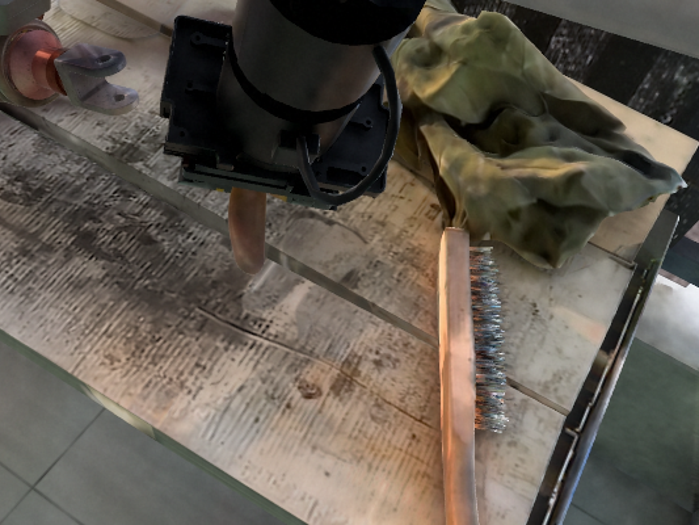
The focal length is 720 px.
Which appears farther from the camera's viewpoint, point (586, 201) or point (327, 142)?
point (586, 201)

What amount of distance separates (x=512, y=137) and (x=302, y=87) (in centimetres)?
30.3

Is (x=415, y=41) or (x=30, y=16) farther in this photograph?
(x=415, y=41)

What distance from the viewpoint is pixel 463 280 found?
18.41 inches

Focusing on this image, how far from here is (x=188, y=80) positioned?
30.7cm

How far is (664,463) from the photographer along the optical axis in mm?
1015

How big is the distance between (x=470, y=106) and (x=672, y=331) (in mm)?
540

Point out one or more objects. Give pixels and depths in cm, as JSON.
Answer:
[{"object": "wooden wire brush", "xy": [450, 268], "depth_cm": 47.2}, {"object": "brown handled knife", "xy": [243, 209], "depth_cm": 38.3}]

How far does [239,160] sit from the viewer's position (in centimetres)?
31.3

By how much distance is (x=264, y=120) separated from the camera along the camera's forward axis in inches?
10.74

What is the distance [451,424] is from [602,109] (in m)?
0.27

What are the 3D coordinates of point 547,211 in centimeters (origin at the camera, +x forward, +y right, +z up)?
(49.1, 13.3, 3.4)

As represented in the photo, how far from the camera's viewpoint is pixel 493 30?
0.48m

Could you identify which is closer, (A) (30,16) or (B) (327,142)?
(B) (327,142)

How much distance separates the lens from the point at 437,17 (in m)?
0.54

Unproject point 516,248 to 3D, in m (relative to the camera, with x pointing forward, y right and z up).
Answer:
(0.512, 0.117, 0.010)

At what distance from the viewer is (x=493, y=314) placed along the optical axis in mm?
466

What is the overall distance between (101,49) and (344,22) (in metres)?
0.26
